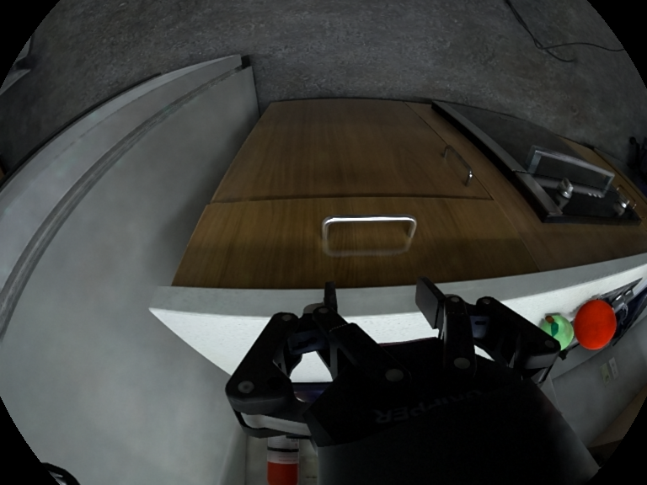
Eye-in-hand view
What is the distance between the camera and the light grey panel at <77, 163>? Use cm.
From the viewpoint of this photo, the light grey panel at <77, 163> is 15.5 cm away.
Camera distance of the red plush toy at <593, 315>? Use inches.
The range from the camera to the red plush toy at <593, 315> is 8.2 in.
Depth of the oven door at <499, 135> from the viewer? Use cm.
In this image, the depth of the oven door at <499, 135> is roughly 49.0 cm.
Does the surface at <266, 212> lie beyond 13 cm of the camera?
Yes
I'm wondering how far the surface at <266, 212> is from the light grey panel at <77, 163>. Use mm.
The light grey panel at <77, 163> and the surface at <266, 212> are 247 mm apart.
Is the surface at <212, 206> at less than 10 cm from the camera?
No
